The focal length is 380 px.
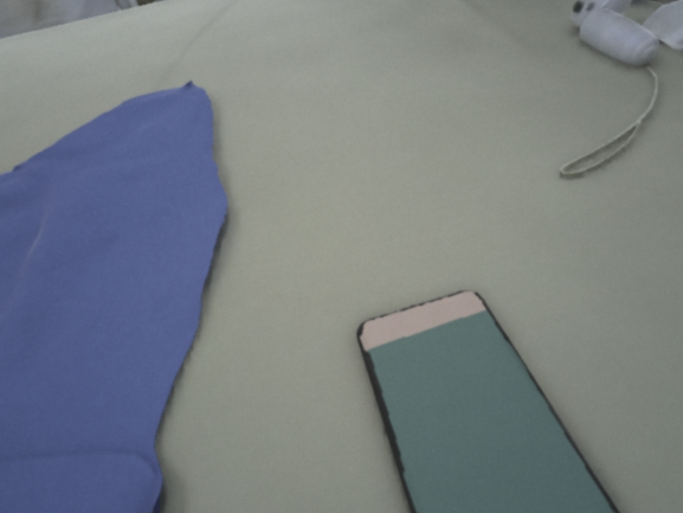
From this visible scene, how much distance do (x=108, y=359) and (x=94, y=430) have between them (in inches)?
1.59

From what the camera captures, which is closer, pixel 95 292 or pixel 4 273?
pixel 95 292

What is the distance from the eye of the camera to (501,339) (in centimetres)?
19.3

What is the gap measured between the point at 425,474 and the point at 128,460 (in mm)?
137

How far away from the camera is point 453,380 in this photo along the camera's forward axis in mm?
182

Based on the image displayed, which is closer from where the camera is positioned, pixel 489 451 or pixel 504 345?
pixel 489 451

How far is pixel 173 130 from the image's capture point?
38.3 cm

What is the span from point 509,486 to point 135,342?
0.678 ft

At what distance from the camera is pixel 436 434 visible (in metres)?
0.17

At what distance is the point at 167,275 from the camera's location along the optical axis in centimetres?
25.8

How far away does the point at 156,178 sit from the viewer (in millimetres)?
331

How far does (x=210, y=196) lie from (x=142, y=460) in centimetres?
19.2

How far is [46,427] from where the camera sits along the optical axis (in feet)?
0.66

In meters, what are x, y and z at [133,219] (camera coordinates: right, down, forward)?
(-0.164, -0.029, 0.303)

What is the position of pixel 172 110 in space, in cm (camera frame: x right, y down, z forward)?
(-18.5, -16.0, 42.0)

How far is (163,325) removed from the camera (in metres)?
0.23

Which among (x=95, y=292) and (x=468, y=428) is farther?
(x=95, y=292)
